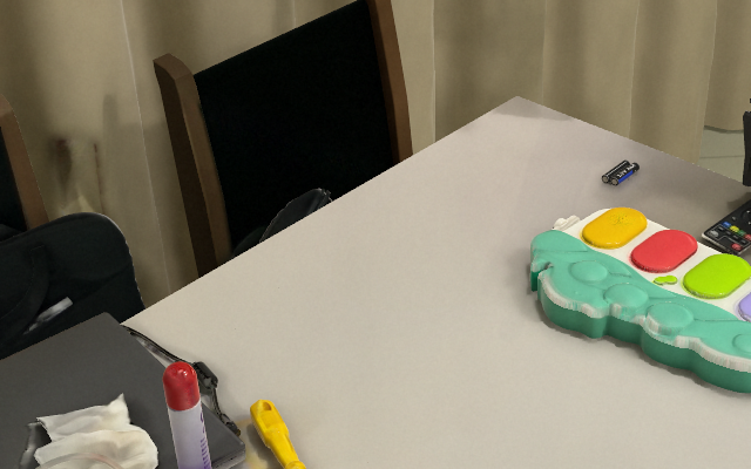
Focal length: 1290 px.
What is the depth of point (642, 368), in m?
1.184
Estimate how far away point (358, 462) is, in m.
1.099
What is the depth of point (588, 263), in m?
1.258
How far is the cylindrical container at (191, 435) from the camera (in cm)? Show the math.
True span ≈ 2.5 cm
Endpoints: (173, 439), (205, 433)
Span in pixels = √((205 - 173)² + (439 - 433)²) = 33 px
Depth = focal length · true span / span in pixels = 1290 · 2.5 / 33 = 97.7 cm
